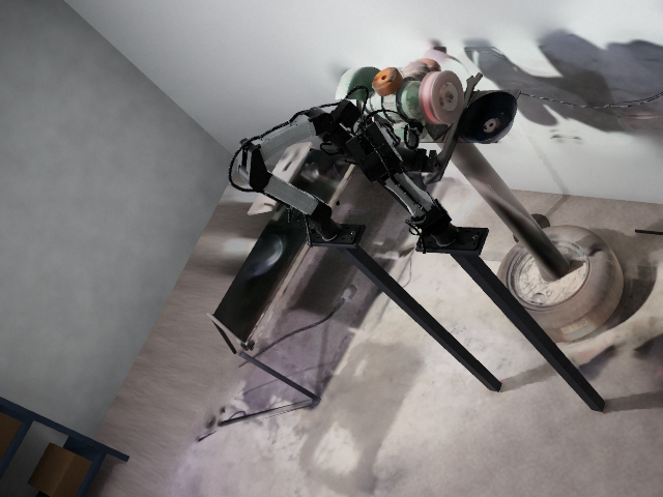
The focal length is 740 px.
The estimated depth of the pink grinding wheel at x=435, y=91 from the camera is 2.15 m.
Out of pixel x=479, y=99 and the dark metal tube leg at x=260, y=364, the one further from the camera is the dark metal tube leg at x=260, y=364.
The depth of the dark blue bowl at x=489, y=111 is 2.25 m.
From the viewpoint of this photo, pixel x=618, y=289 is 2.97 m away.
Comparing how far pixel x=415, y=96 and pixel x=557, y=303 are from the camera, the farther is pixel x=557, y=303.
